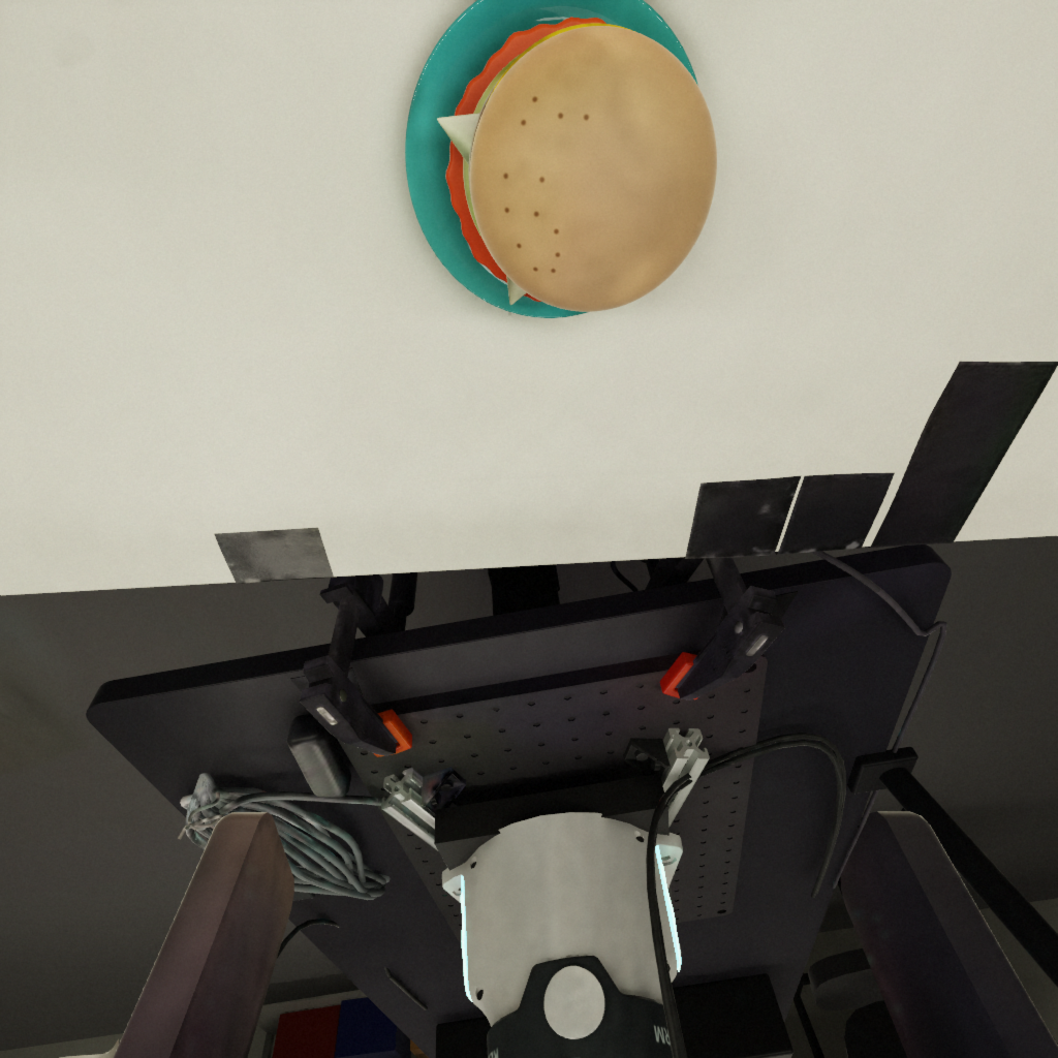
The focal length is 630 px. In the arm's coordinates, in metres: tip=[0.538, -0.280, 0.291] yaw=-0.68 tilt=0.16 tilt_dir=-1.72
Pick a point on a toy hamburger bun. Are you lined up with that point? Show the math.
Toy hamburger bun: at (563, 176)
Where the gripper would land: (505, 335)
Error right in the image: about 0.012 m
Error up in the image: about 0.069 m
Image right, in the arm's axes = (cos(yaw), sin(yaw)) = (cos(-0.68), sin(-0.68)) = (0.778, -0.629)
Image up, in the arm's axes = (-sin(yaw), cos(yaw)) = (0.629, 0.778)
Move = error right * image right + error up * image up = 0.012 * (0.778, -0.629) + 0.069 * (0.629, 0.778) = (0.053, 0.046) m
New position = tip + move = (0.538, -0.280) + (0.053, 0.046) = (0.591, -0.234) m
Distance to move = sqrt(0.053^2 + 0.046^2) = 0.070 m
Lined up (within 0.02 m)? 0.070 >= 0.02, so no
